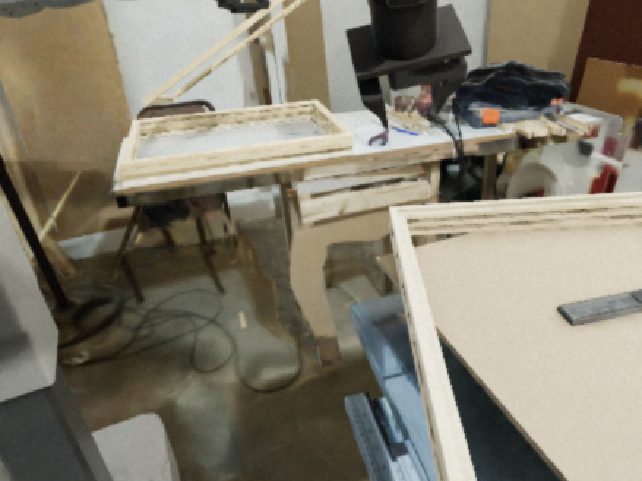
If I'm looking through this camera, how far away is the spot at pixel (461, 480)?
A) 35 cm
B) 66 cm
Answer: A
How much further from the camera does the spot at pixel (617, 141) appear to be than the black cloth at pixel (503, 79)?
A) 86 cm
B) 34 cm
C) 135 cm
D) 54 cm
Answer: D
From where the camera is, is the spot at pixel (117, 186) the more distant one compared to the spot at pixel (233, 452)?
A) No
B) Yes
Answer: A
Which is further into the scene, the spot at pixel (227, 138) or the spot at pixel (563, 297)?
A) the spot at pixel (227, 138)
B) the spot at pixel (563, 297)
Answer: A
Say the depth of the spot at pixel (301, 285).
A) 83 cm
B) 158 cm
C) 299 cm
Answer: B
